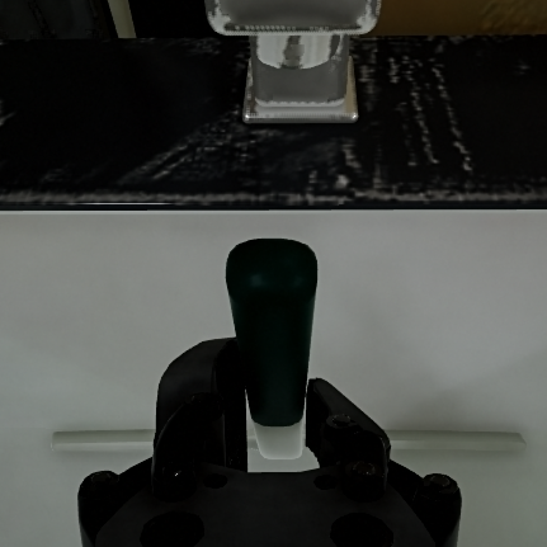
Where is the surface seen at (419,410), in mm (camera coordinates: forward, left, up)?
(302, -78, -73)

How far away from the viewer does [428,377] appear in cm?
28.5

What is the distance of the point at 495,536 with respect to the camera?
28.2 cm

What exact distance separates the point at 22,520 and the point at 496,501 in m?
0.247

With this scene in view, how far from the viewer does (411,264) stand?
0.229 m

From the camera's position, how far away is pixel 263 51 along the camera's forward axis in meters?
0.123

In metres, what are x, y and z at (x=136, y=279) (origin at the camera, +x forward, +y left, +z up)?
(0.242, 0.057, -0.003)

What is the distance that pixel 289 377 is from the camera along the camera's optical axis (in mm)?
173

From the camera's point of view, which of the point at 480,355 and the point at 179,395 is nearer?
the point at 179,395

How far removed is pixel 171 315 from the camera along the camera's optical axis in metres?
0.258

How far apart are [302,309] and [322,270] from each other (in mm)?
97

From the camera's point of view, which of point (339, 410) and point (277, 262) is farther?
point (339, 410)

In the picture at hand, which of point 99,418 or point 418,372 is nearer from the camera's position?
point 418,372

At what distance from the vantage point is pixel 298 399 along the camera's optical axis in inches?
7.55

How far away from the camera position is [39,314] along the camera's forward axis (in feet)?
0.857

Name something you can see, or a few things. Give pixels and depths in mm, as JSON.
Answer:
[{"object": "squeegee", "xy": [284, 289], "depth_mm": 131}]

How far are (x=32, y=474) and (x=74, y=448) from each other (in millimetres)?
32

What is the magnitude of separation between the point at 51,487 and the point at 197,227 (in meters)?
0.183
